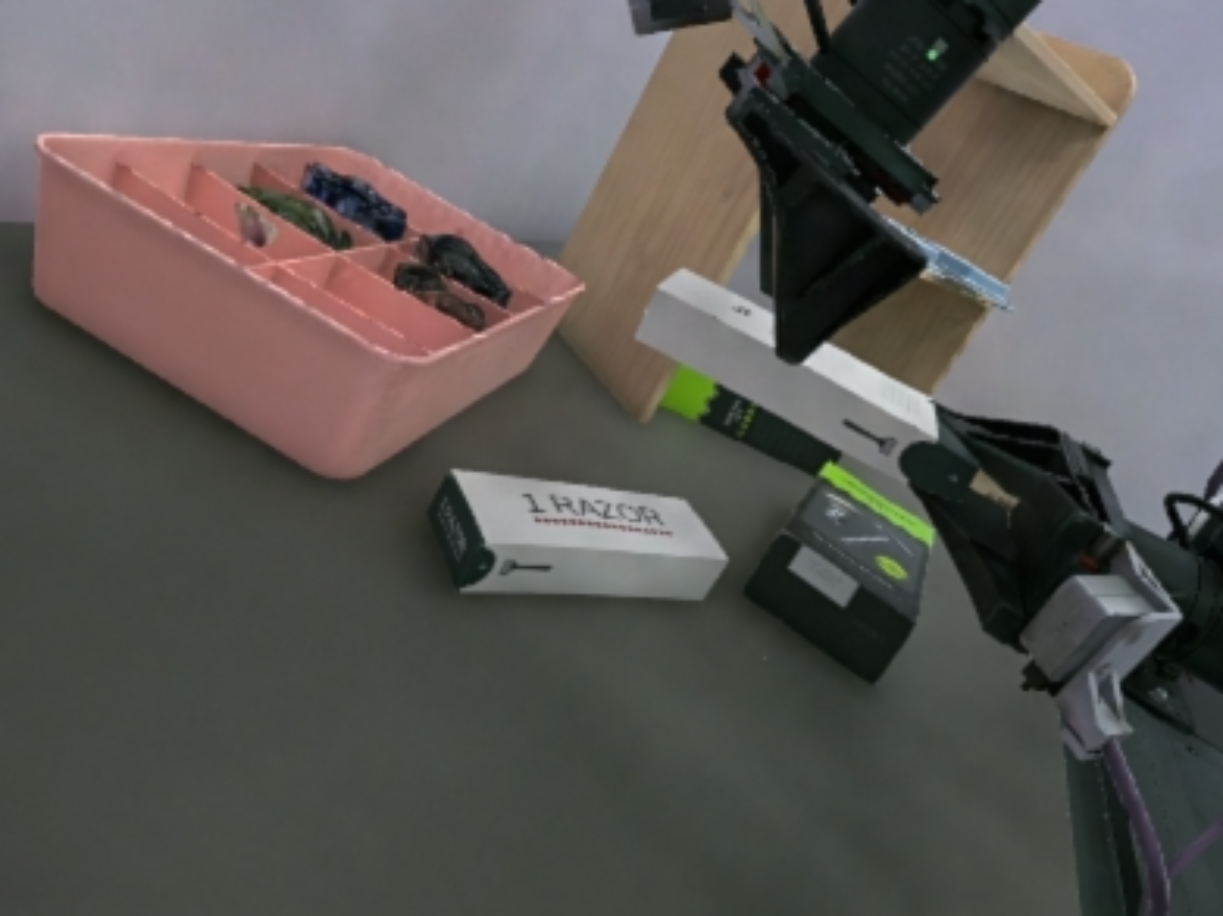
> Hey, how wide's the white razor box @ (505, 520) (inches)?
2.5
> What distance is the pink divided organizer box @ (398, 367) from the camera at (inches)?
16.4
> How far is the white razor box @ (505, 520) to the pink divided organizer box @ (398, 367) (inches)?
3.7
